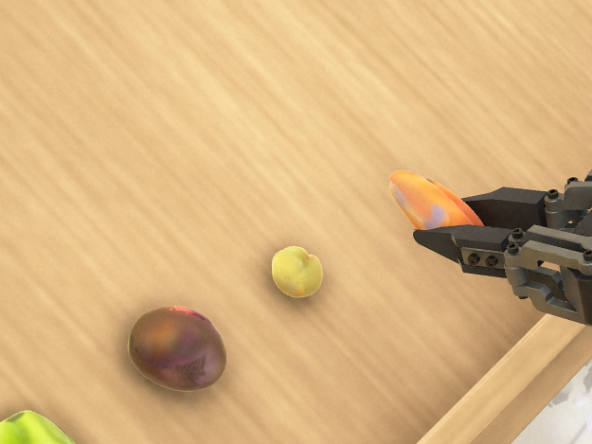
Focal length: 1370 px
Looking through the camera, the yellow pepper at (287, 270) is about 697mm away.
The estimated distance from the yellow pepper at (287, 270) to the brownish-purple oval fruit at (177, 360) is 82mm.
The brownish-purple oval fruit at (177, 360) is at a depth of 649mm.
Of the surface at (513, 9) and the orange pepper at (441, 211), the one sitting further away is the surface at (513, 9).
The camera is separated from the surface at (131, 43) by 761mm.
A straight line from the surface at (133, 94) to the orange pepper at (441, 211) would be 187mm long.
